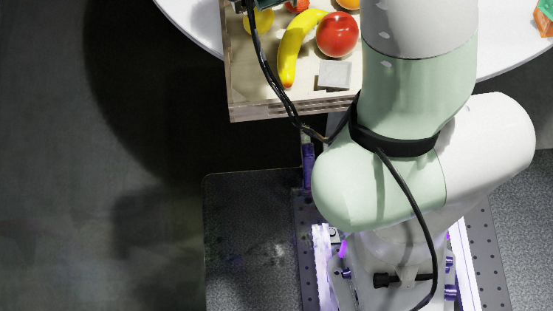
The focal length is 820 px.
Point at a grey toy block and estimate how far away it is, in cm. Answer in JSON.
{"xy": [334, 72], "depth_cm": 140.2}
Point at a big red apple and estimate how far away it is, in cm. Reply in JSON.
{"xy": [329, 40], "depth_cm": 142.8}
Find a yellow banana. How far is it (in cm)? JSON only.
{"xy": [288, 39], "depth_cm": 146.4}
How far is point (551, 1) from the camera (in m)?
1.378
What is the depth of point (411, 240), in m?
1.003
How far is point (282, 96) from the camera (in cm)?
108.6
